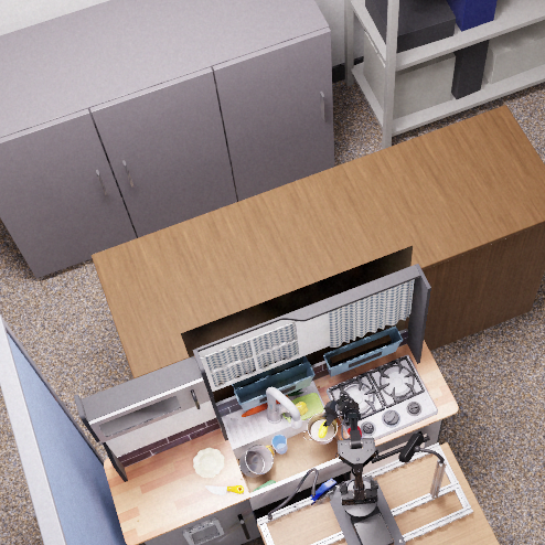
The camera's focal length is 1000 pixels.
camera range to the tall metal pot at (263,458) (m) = 3.2
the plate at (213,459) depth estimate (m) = 3.1
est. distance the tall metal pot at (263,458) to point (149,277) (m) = 0.7
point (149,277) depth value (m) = 3.2
